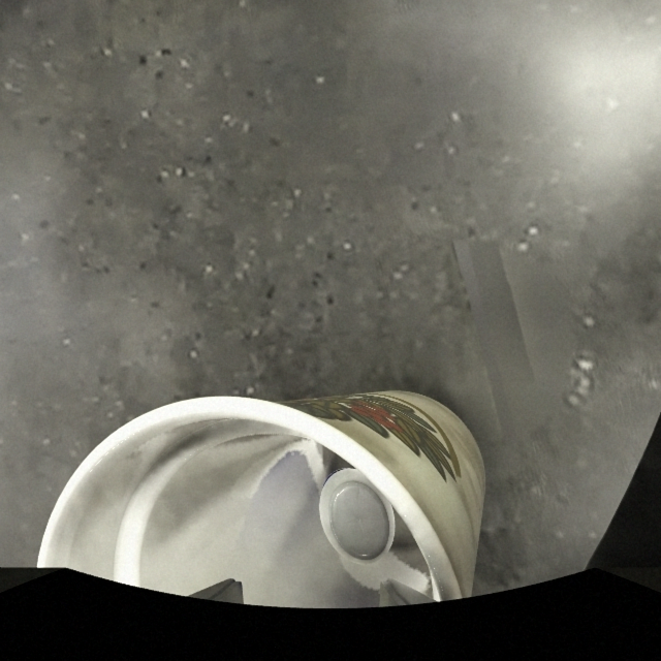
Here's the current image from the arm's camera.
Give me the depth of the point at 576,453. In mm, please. about 256 mm
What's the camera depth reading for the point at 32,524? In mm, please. about 331 mm
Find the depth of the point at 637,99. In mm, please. about 247 mm
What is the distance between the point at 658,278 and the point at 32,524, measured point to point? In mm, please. about 286 mm
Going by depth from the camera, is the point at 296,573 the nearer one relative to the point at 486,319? yes
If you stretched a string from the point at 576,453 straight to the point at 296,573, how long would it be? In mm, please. about 108 mm
